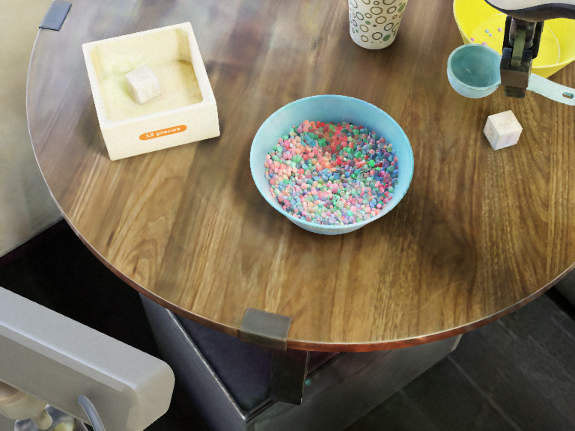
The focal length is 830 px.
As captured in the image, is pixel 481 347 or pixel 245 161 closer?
pixel 245 161

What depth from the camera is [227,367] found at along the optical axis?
1272mm

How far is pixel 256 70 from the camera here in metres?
1.042

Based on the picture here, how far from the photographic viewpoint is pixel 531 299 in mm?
893

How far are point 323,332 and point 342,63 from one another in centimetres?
36.9

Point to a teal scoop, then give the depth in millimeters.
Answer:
[480,81], 919 millimeters

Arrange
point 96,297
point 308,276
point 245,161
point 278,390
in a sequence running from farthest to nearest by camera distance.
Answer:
point 96,297
point 278,390
point 245,161
point 308,276

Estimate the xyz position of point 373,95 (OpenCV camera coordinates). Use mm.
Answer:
(107, -148, 1022)

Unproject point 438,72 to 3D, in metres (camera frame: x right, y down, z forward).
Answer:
(0.190, -0.180, 1.042)

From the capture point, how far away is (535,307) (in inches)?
79.08

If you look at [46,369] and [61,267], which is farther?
[61,267]

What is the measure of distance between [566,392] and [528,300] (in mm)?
1129

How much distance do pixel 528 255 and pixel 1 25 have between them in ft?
3.505

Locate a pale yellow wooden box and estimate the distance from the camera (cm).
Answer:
[183, 123], 94.6 cm

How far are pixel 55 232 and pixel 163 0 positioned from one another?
43.86 inches

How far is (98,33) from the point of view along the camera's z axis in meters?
1.074

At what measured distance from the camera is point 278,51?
1059 mm

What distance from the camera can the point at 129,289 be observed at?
201.7 centimetres

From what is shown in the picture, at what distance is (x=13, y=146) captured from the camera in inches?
69.49
